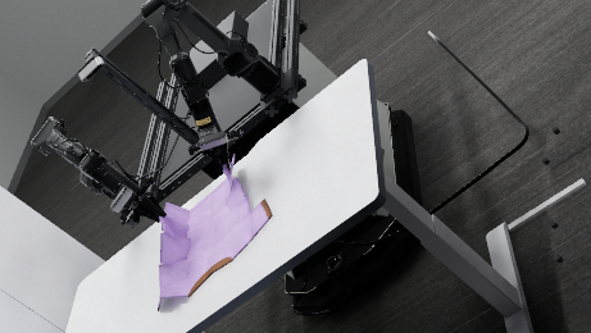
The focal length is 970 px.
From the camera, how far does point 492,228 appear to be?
9.560ft

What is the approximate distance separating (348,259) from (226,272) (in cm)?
83.1

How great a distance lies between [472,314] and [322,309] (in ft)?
1.961

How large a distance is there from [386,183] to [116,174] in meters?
0.705

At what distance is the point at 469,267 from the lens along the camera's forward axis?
248.0 cm

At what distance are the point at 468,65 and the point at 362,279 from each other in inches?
39.07

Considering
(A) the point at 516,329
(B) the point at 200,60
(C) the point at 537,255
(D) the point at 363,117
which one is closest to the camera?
(D) the point at 363,117

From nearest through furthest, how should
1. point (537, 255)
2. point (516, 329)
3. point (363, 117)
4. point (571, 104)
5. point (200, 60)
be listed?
point (363, 117), point (516, 329), point (537, 255), point (571, 104), point (200, 60)

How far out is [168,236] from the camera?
2.530m

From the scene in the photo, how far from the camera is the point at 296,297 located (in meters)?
3.302

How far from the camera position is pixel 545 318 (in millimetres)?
2531

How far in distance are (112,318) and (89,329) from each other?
113 mm

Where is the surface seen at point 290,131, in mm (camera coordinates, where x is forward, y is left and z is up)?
(2593, 14, 94)

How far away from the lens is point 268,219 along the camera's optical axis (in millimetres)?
2357

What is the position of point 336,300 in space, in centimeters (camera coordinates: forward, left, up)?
(314.6, -13.2, -43.3)

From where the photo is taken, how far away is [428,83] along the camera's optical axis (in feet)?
12.278

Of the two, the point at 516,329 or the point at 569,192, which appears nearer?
the point at 516,329

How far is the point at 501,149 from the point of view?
3.132 meters

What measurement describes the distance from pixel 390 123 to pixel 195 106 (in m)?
1.165

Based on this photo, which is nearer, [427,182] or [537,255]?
[537,255]

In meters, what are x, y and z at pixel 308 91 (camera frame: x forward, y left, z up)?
(3.204, -0.042, 0.248)

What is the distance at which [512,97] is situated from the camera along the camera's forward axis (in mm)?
3271

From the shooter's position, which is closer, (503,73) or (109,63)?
(109,63)
